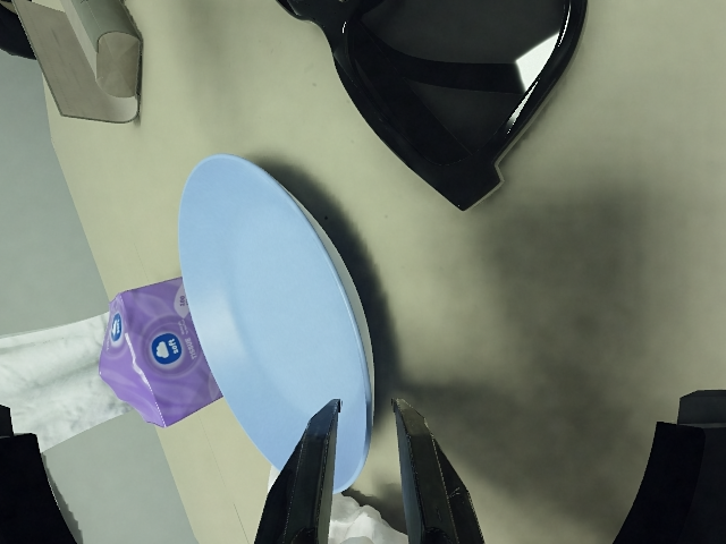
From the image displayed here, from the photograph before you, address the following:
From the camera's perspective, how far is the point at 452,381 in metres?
0.120

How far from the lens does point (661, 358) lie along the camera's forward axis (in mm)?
75

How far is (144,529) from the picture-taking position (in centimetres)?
110.6

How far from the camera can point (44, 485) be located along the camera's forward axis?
0.038 feet

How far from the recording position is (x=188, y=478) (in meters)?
0.653

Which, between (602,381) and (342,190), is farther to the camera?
(342,190)

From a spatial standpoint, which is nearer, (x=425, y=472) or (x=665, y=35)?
(x=665, y=35)

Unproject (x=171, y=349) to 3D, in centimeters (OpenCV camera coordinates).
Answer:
(-16.7, 6.8, 27.2)

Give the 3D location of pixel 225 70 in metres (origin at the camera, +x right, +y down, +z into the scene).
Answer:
(-0.077, -0.113, 0.175)

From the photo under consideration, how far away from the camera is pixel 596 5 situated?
0.223 ft

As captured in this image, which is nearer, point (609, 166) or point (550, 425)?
point (609, 166)

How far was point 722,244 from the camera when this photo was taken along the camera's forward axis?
64 millimetres

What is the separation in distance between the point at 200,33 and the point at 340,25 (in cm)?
14.4

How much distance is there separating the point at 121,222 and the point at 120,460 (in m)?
1.096

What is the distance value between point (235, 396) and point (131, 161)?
0.301m

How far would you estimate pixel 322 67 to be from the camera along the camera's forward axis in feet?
0.412

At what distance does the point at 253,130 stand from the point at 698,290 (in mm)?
187
